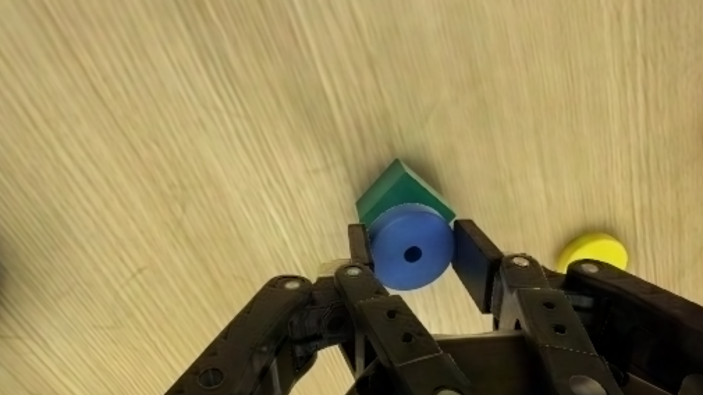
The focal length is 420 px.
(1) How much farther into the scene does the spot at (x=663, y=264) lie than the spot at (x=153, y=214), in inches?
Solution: 1.4
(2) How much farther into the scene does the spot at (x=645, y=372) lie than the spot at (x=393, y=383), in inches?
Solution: 1.0
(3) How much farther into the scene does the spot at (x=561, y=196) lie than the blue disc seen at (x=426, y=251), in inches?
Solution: 2.3
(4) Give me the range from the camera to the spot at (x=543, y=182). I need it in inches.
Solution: 8.7
